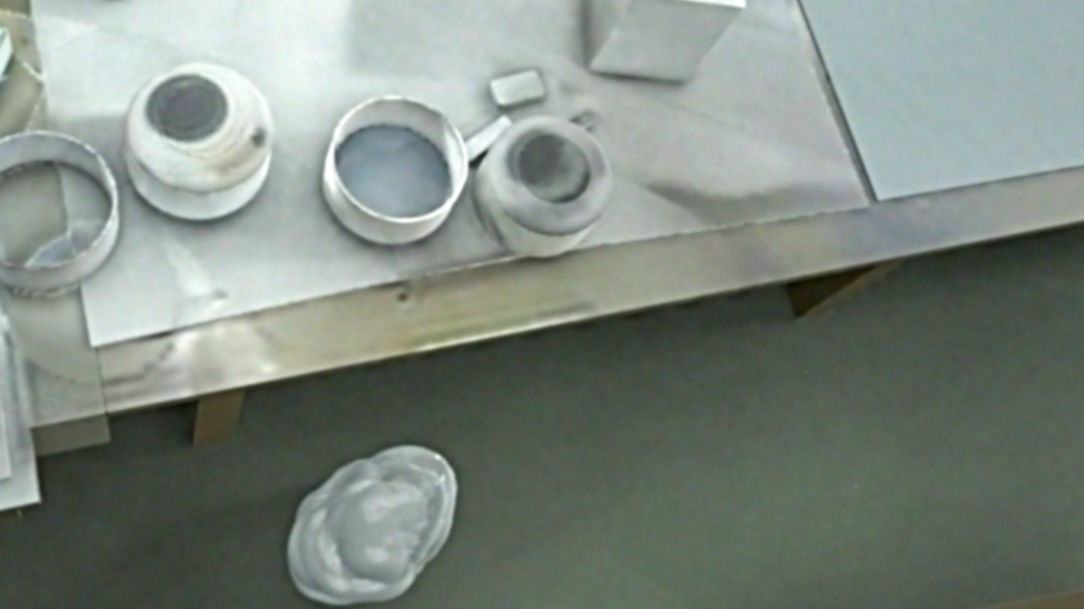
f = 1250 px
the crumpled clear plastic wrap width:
15 centimeters
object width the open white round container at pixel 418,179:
15 centimeters
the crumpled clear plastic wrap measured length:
22 centimeters
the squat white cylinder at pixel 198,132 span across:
14 centimeters
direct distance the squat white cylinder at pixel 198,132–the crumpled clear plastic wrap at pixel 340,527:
49 centimeters
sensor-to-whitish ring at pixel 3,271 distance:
118 centimeters
